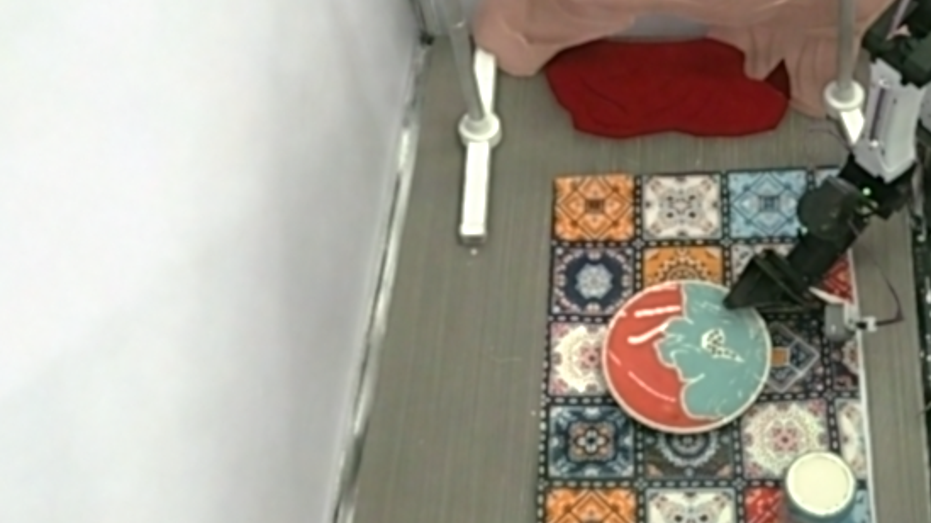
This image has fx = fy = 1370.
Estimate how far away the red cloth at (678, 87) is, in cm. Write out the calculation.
Real size ≈ 35.0 cm
Edges: (551, 89), (790, 86)
Size in pixels = √((790 - 551)² + (89 - 86)²) = 239 px
Depth = focal length · real size / size in pixels = 1370 · 35.0 / 239 = 200.6 cm
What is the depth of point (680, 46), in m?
2.037
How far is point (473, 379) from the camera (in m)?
1.762
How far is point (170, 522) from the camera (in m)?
1.210
